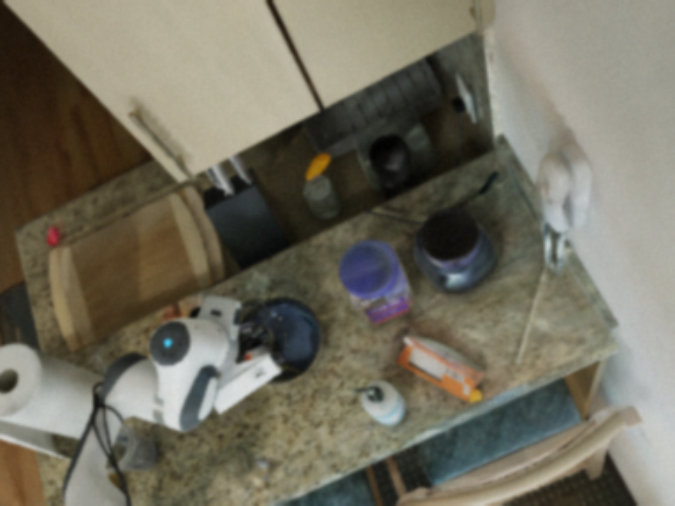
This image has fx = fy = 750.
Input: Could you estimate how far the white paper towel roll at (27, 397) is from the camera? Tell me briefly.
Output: Roughly 1.38 m from the viewpoint.
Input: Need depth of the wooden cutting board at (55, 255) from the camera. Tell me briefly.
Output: About 1.94 m.
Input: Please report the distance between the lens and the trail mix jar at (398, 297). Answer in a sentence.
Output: That's 1.45 m.
